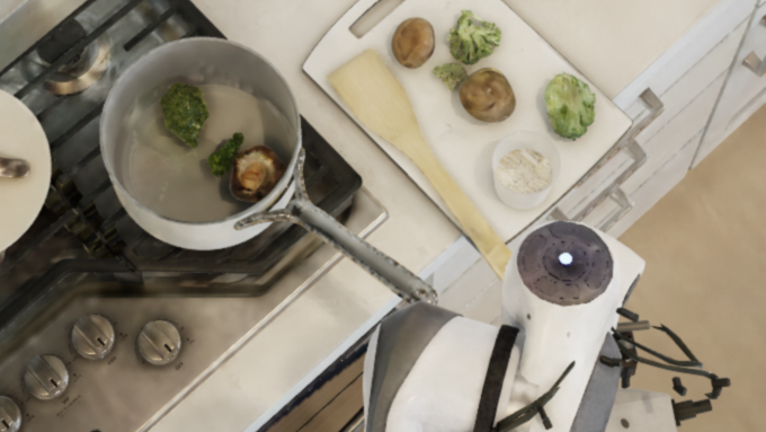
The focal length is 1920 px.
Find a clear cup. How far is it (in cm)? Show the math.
Location: (541, 141)
Endpoints: (526, 129), (526, 208)
Size in pixels = 208 - 129 = 79 px
True size: about 8.4 cm
Depth = focal length * true size / size in pixels = 1920 * 8.4 / 79 = 204.2 cm
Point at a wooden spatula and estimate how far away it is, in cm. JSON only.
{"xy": [377, 82], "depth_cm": 204.9}
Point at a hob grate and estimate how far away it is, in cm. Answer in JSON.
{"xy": [134, 262], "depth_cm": 196.0}
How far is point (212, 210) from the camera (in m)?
1.969
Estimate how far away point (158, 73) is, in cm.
197.7
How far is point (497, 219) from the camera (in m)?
1.983
